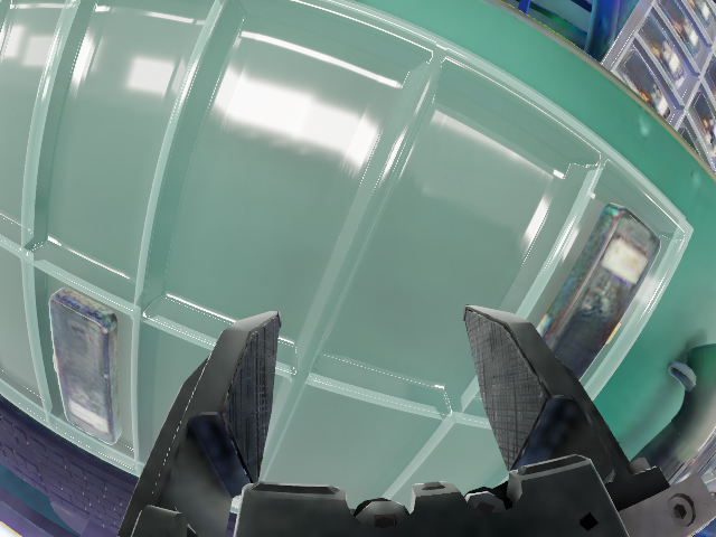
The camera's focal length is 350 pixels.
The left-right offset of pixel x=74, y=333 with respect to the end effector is 6.6 inches to the left.
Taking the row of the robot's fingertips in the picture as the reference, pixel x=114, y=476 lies below it.
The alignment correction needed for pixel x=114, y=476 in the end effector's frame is 8.5 inches to the left and 7.9 inches down.
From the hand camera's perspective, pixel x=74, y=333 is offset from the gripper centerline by 1.7 inches down.
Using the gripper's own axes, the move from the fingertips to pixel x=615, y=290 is 5.1 inches to the right, 0.8 inches down and 1.4 inches forward.
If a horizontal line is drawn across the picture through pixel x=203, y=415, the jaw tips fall above it.
